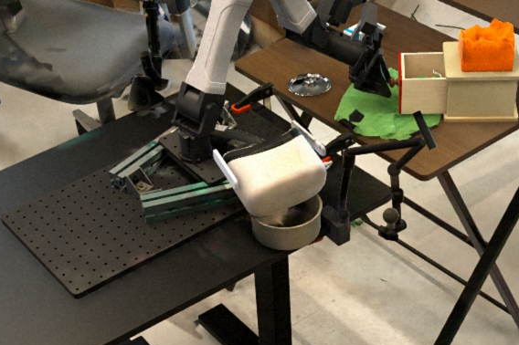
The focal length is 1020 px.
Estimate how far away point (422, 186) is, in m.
3.122
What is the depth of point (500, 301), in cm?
270.7
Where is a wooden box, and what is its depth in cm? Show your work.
Pixel: (474, 100)
Edge pixels: (389, 81), (518, 81)
Size in pixels = 518 - 389 = 129 px
Physical size ≈ 26.5 cm
Distance from the camera = focal length × physical size / size in pixels = 1020 × 26.5 / 129 = 209.5 cm
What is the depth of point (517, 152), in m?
3.202
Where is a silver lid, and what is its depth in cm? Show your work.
Pixel: (312, 88)
Edge pixels: (288, 84), (331, 84)
Size in pixels = 331 - 288 = 43 px
Physical size ≈ 9.9 cm
Distance from the camera = focal length × physical size / size in pixels = 1020 × 9.9 / 43 = 234.8 cm
